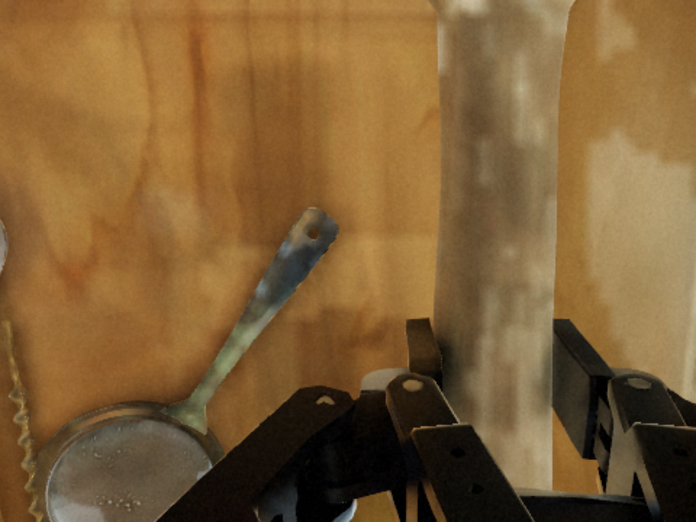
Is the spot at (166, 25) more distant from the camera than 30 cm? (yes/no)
no
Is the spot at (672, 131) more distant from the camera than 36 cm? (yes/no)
no
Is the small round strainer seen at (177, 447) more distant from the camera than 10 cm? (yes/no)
yes
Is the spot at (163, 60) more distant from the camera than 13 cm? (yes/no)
yes
